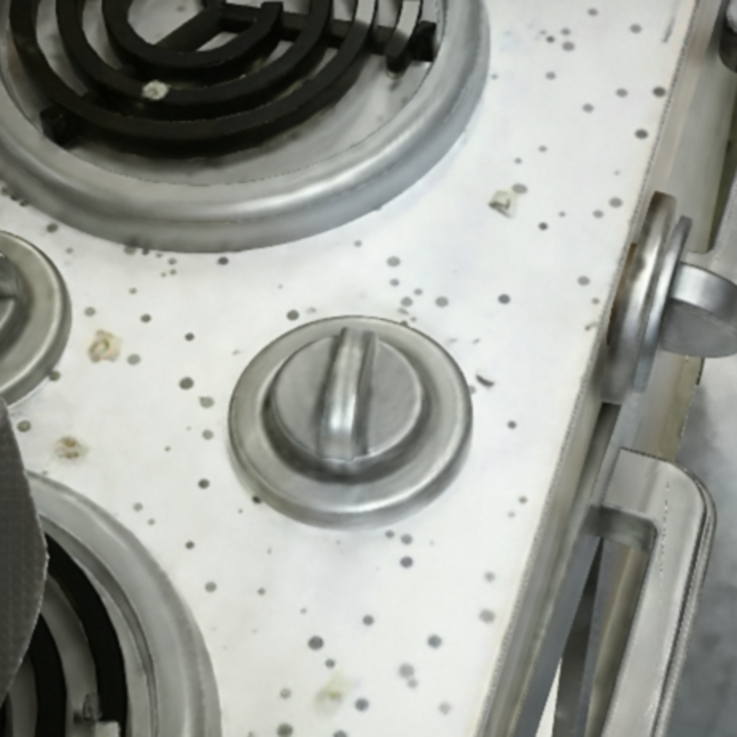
- distance camera to the point at (31, 608) (inches): 6
- the hob knob at (315, 411) depth estimate (inches): 16
- the oven knob at (713, 323) z distance from camera (inches): 19
